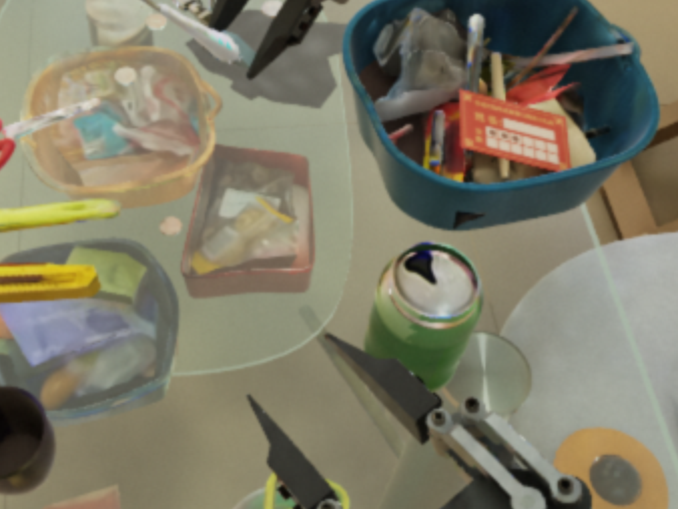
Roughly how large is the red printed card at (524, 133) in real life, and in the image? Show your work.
Actual span ≈ 8.9 cm
Endpoints: (459, 118), (569, 145)
Apparent span = √((569 - 459)² + (145 - 118)²) = 113 px
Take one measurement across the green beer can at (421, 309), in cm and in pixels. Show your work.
Actual span ≈ 6.4 cm
Endpoints: (375, 288), (471, 333)
Apparent span = √((471 - 375)² + (333 - 288)²) = 106 px
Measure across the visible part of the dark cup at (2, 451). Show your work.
Actual span ≈ 6.5 cm
Endpoints: (2, 387), (2, 494)
Apparent span = 494 - 387 = 107 px
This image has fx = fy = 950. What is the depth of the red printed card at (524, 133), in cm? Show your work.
Distance from the camera = focal length · actual span / apparent span = 950 · 8.9 / 113 = 74.8 cm
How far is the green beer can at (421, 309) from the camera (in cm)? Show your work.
Distance from the camera = focal length · actual span / apparent span = 950 · 6.4 / 106 = 57.4 cm
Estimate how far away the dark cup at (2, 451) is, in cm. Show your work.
Distance from the camera = focal length · actual span / apparent span = 950 · 6.5 / 107 = 57.7 cm
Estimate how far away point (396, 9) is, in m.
0.779
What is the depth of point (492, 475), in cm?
32.6
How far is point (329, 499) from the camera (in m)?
0.345
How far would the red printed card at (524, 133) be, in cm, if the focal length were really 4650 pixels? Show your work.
Distance from the camera = focal length · actual span / apparent span = 4650 · 8.9 / 113 = 366.2 cm
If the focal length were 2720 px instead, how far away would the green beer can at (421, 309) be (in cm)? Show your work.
Distance from the camera = focal length · actual span / apparent span = 2720 · 6.4 / 106 = 164.2 cm
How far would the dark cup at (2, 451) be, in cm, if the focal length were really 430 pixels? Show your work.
Distance from the camera = focal length · actual span / apparent span = 430 · 6.5 / 107 = 26.1 cm
